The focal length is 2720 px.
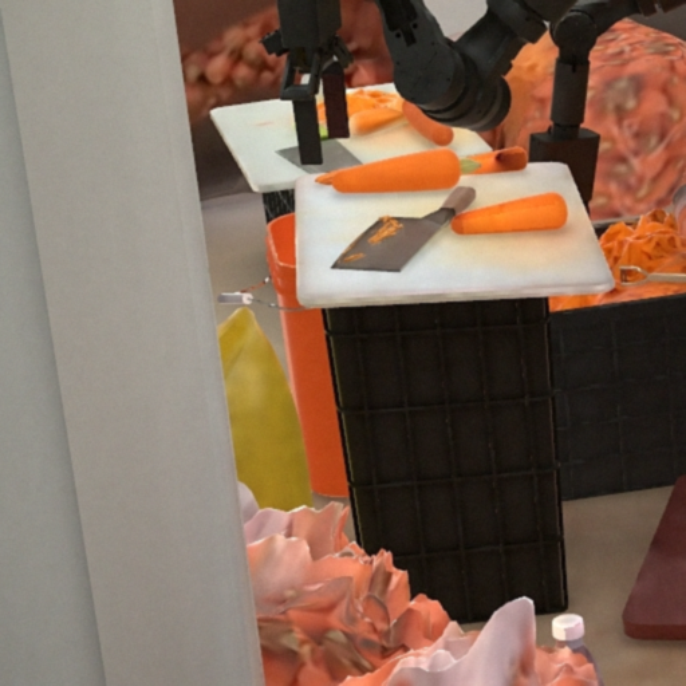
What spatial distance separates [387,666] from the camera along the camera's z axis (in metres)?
2.57

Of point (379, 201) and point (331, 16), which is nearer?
point (331, 16)

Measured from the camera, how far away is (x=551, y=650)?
8.510 ft

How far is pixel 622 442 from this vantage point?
3608 millimetres

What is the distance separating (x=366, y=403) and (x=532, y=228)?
0.30 meters

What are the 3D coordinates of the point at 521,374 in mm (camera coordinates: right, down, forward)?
(210, 37, 3196)

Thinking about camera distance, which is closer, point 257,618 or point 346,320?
point 257,618

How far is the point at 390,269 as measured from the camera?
3153mm

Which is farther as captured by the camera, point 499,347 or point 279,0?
point 499,347

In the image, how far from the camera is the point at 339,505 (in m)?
2.85

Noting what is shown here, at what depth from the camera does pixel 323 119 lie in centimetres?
426.6

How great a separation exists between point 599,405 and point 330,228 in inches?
19.21

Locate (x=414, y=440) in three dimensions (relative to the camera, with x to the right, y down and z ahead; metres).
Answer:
(0.085, 0.115, 3.220)

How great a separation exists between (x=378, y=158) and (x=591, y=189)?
15.68 inches

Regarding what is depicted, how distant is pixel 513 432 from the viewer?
3.22 m

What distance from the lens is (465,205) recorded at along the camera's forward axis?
11.079 ft

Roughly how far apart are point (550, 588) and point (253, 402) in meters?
0.45
